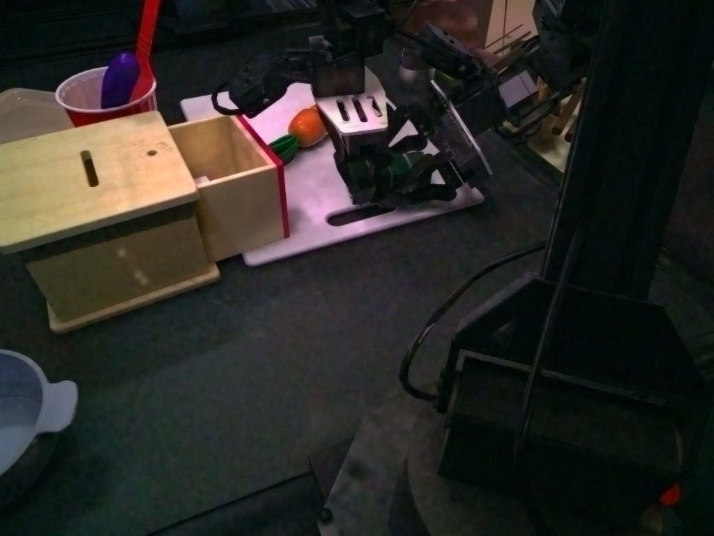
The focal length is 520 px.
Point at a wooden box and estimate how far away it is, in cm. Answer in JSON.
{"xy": [145, 238], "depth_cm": 44.2}
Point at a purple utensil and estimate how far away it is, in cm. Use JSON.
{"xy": [128, 75], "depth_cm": 49.6}
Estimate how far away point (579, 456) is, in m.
0.211
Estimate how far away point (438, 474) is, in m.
0.260
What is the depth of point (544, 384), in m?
0.229
